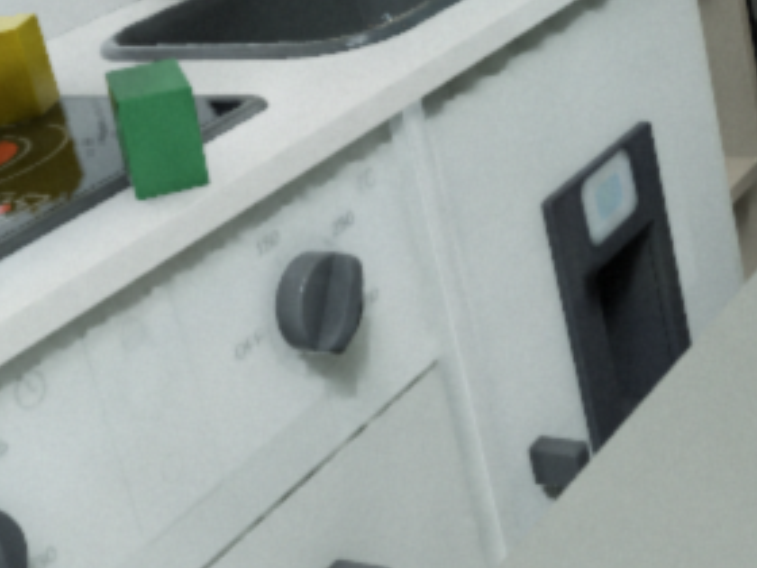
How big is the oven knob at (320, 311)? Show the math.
True size ~ 3.8 cm
Edge pixels: (320, 251), (320, 353)
Apparent size = 353 - 251 = 102 px
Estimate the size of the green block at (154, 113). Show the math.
True size ~ 4.9 cm
Edge pixels: (144, 65), (171, 194)
Apparent size = sqrt((171 - 144)**2 + (194 - 65)**2) = 132 px
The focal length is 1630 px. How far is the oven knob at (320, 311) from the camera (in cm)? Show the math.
Depth = focal length * true size / apparent size = 1630 * 3.8 / 102 = 60.7 cm
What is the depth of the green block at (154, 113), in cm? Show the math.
Depth = focal length * true size / apparent size = 1630 * 4.9 / 132 = 60.5 cm
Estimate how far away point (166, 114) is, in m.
0.57
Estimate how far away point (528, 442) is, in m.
0.77
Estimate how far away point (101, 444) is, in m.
0.54
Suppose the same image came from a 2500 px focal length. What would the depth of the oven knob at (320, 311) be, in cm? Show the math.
Depth = focal length * true size / apparent size = 2500 * 3.8 / 102 = 93.1 cm
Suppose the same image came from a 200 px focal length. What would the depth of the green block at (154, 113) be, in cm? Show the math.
Depth = focal length * true size / apparent size = 200 * 4.9 / 132 = 7.4 cm
